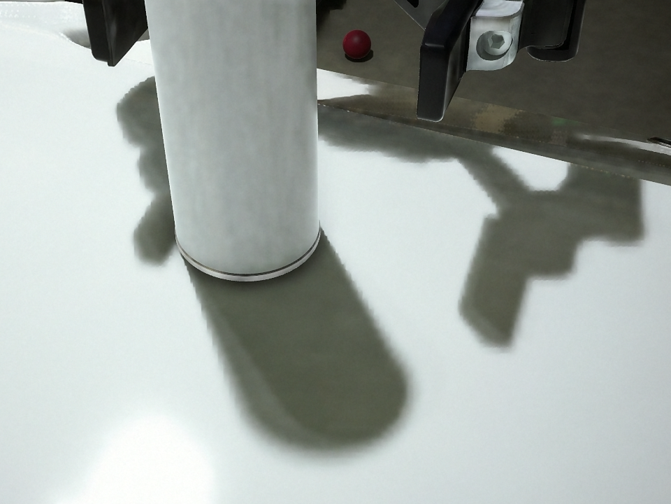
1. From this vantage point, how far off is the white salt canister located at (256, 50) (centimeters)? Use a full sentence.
The range from the camera to the white salt canister located at (256, 50) is 24.1 cm.
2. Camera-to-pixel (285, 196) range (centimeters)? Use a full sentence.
Relative to the camera, pixel (285, 196) sits at a depth of 27.3 cm.
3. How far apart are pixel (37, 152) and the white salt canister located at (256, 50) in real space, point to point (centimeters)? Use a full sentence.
The direct distance between pixel (37, 152) and the white salt canister located at (256, 50) works out to 11.8 cm.
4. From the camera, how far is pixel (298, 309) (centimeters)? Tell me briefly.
The z-distance from the camera to pixel (298, 309) is 28.2 cm.
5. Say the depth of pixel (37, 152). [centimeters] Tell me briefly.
The depth at pixel (37, 152) is 33.1 cm.
